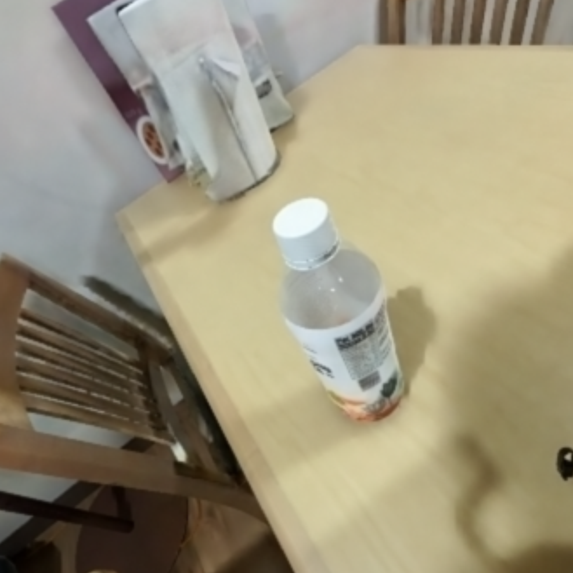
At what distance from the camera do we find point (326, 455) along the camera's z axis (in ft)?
0.952

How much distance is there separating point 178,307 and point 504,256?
0.414 metres

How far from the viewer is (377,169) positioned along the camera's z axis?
55.5cm

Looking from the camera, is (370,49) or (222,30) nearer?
(222,30)

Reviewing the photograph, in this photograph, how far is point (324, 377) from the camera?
25.1 centimetres

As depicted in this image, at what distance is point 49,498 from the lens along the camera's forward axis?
3.600ft

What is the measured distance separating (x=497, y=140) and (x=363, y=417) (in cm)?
43.5

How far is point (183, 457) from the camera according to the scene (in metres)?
0.597

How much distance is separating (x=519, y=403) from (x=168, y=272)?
502 millimetres

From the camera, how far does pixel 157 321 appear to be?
1.015 m

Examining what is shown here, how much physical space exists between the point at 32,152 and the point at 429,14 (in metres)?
1.081

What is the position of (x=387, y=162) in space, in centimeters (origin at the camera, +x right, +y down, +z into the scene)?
(15.3, -18.1, 55.7)

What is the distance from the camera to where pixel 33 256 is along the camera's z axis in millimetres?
764

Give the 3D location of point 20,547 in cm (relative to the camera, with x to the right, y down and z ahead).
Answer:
(-98.4, 97.5, 112.0)

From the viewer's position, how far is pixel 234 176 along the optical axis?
627 mm
